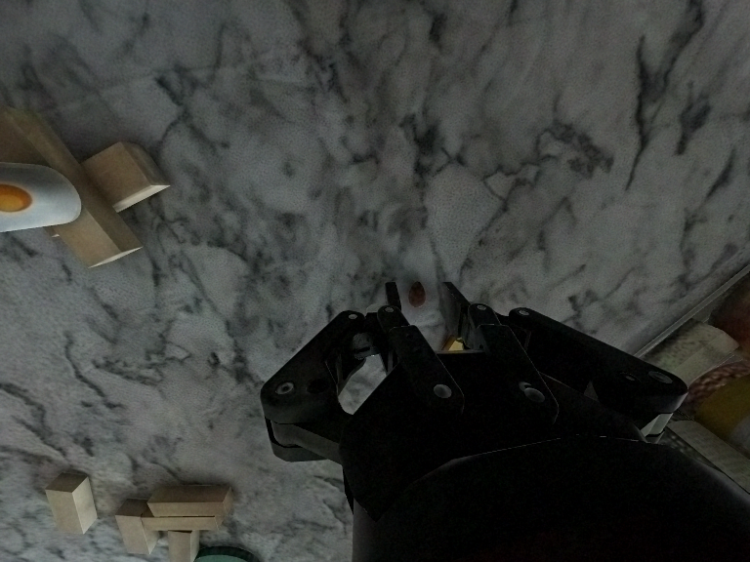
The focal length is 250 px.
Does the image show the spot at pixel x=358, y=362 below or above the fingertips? Below
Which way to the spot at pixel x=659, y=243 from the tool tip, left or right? Right
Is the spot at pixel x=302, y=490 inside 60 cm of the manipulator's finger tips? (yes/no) Yes
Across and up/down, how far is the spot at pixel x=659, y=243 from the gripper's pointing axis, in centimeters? Right: 17.3 cm and up: 3.2 cm
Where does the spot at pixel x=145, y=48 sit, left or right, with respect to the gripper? Left
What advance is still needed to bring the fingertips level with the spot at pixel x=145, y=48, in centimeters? 1.5 cm
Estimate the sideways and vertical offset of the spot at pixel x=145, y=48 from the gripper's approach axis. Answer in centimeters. Left: 14.9 cm and up: 13.7 cm
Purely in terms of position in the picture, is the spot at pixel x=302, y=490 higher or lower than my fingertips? Lower
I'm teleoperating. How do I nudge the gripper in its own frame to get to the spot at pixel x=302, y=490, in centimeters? Left: 10.8 cm, down: 24.0 cm and forward: 1.1 cm
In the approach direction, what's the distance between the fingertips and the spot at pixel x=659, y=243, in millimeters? 11 mm
